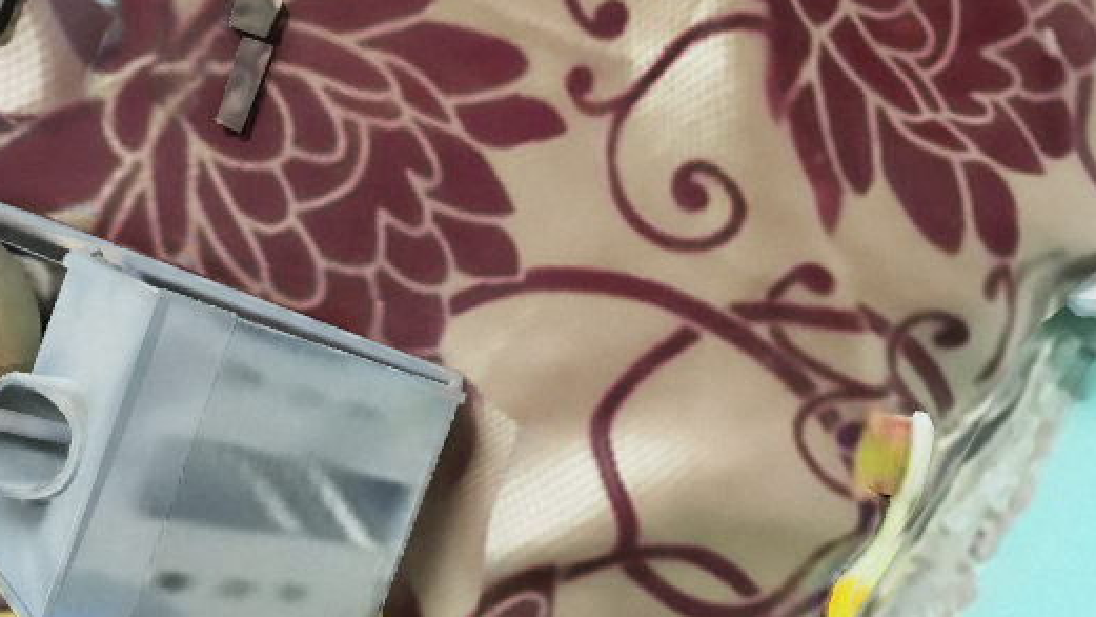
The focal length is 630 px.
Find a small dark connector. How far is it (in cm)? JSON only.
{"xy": [253, 49], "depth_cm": 18.0}
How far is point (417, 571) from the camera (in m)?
0.200
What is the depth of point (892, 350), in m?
0.218
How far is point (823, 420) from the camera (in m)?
0.214
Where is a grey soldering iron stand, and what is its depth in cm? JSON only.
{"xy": [224, 403], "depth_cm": 12.4}
